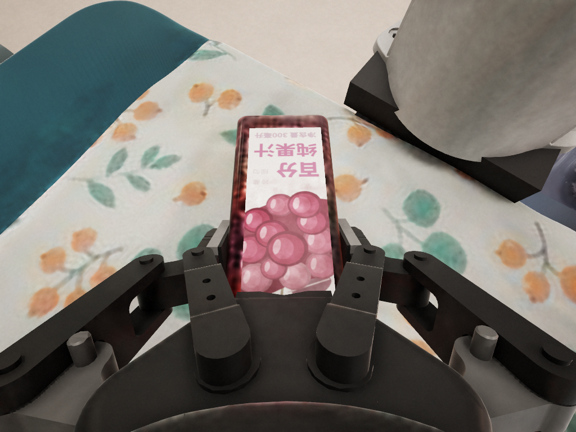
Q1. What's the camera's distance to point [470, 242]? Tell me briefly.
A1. It's about 21.5 centimetres away.

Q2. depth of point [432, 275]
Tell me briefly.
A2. About 9.4 centimetres.

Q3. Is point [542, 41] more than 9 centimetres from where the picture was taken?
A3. yes

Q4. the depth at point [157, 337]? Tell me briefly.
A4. Estimated at 18.9 centimetres.

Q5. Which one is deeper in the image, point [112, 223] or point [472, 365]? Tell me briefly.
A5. That would be point [112, 223].

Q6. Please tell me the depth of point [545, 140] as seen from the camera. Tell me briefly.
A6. The camera is 20.6 centimetres from point [545, 140].

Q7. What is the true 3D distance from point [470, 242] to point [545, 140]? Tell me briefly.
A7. They're about 9.4 centimetres apart.

